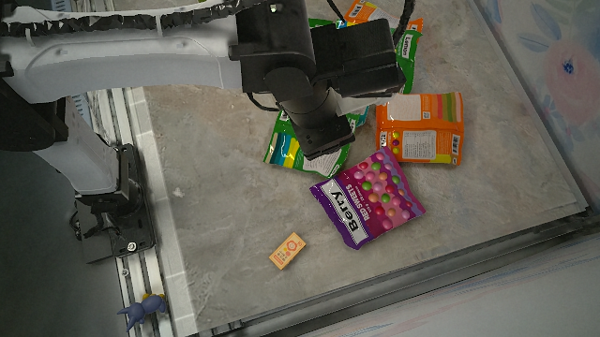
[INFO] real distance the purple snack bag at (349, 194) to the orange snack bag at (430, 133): 7.1 in
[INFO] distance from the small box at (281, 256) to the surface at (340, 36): 16.5 in
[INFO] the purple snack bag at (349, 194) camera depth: 28.2 in
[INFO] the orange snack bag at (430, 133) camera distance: 29.1 in
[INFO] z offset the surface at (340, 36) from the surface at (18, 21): 2.9 in
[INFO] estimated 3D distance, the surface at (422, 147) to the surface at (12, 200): 29.6 in
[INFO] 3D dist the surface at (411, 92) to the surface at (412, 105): 2.7 in
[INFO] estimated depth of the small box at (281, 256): 27.9 in
